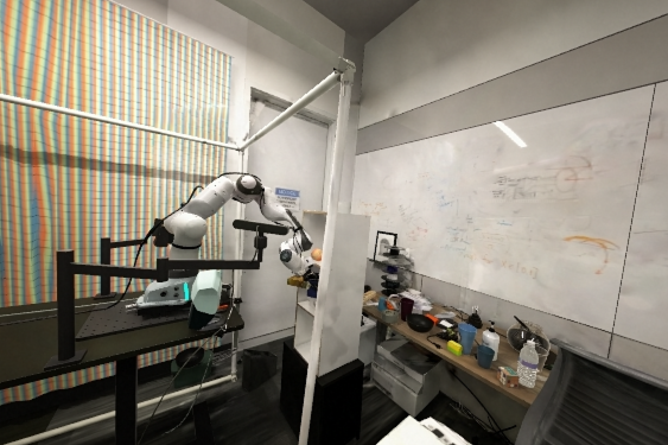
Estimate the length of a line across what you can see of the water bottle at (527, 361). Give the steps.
Real size: about 19.5 cm
Edges: (524, 385), (531, 340)
Size in pixels = sqrt((531 - 524)^2 + (385 - 340)^2) = 46 px
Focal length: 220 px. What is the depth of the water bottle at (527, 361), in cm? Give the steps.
Distance from the camera = focal length * real size / size in pixels = 220 * 19.5 / 46 = 93.3 cm
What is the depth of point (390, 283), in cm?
190.1
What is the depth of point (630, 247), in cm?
106.7
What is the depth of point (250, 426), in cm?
139.5
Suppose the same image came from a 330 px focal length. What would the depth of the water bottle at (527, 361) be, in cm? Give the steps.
Distance from the camera = focal length * real size / size in pixels = 330 * 19.5 / 46 = 139.9 cm
